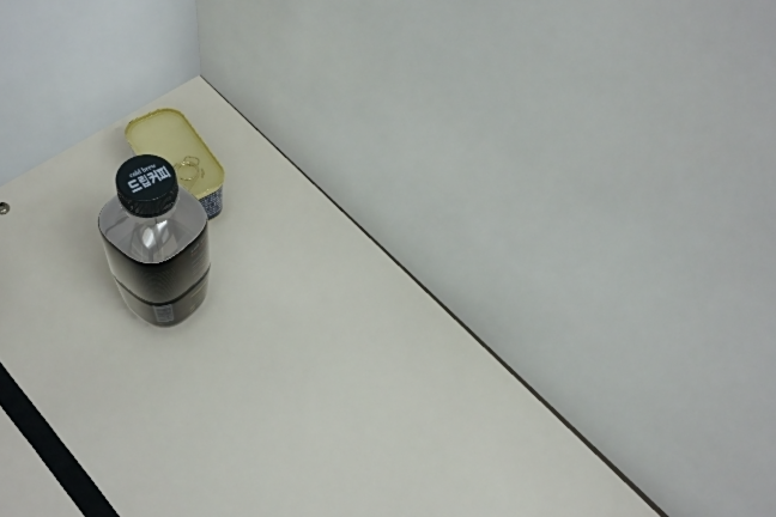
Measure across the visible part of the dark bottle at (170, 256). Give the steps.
Real size ≈ 7.3 cm
Edges: (109, 264), (210, 251)
Size in pixels = sqrt((210 - 109)^2 + (264 - 251)^2) = 102 px
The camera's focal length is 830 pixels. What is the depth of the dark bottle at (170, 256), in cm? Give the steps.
Distance from the camera = focal length * real size / size in pixels = 830 * 7.3 / 102 = 59.4 cm
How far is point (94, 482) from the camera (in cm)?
60.2
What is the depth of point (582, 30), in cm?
43.7
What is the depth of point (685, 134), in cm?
42.5
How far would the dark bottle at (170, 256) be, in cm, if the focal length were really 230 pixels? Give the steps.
Distance from the camera = focal length * real size / size in pixels = 230 * 7.3 / 102 = 16.5 cm
